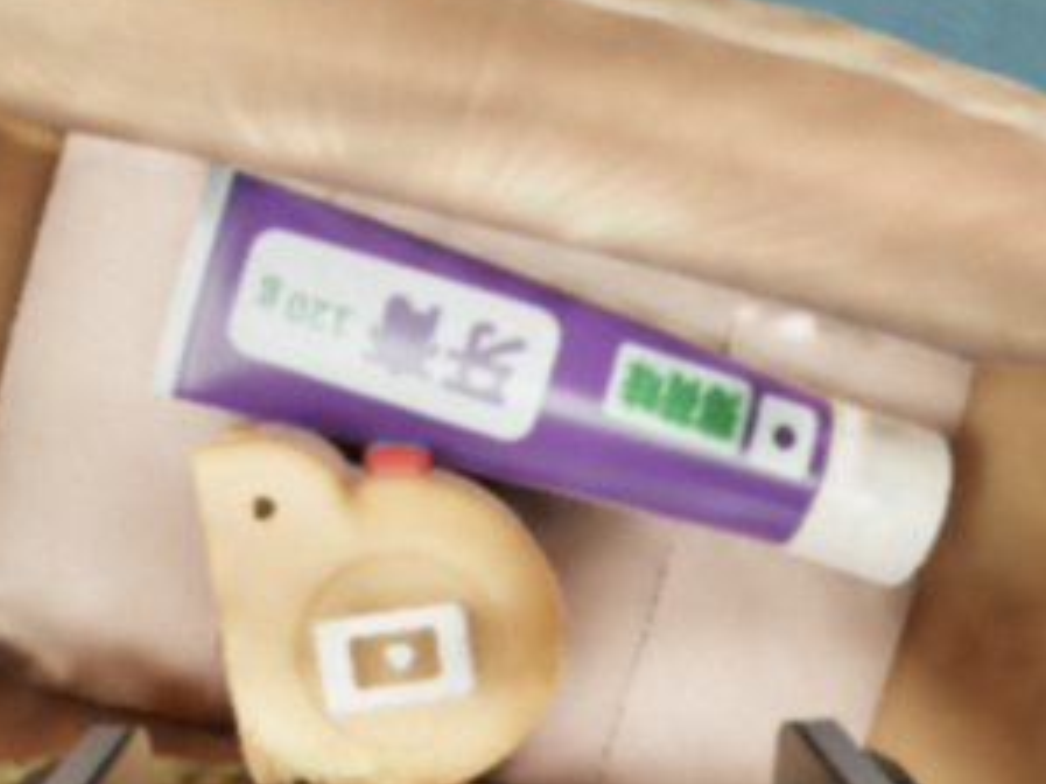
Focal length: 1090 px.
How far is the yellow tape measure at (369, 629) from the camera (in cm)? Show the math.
Real size ≈ 6.6 cm
Edges: (217, 608), (563, 656)
Size in pixels = √((563 - 217)² + (656 - 608)²) = 349 px
Distance = focal length · real size / size in pixels = 1090 · 6.6 / 349 = 20.6 cm
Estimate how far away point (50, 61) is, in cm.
12.8
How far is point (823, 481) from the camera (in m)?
0.201
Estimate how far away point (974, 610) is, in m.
0.213
